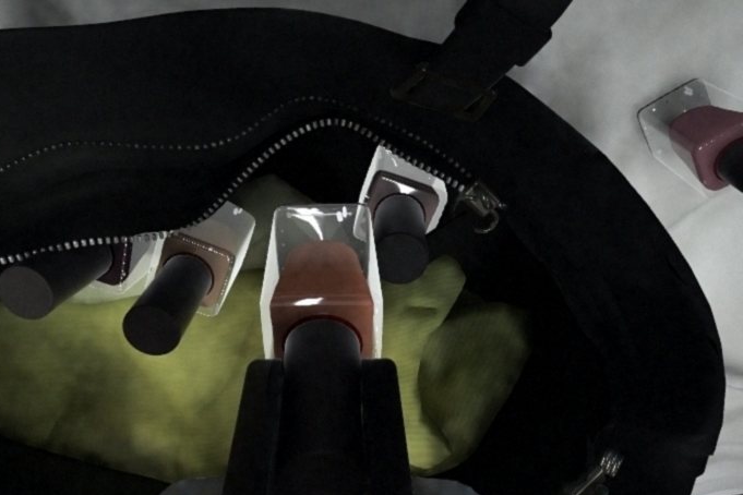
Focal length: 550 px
How far do the fingertips need to slide left or right to match up with the pink nail polish at pixel [675, 117]? Roughly is fine. Reply in plain English. It's 14 centimetres to the right.
What forward advance puts the fingertips level with the pink nail polish at pixel [675, 117]? Roughly is fine. Reply in plain English. The pink nail polish at pixel [675, 117]: 13 centimetres.
my fingertips and the reddish-brown nail polish at pixel [336, 284]: how far apart? Roughly is fine. Reply in plain English. About 2 centimetres.
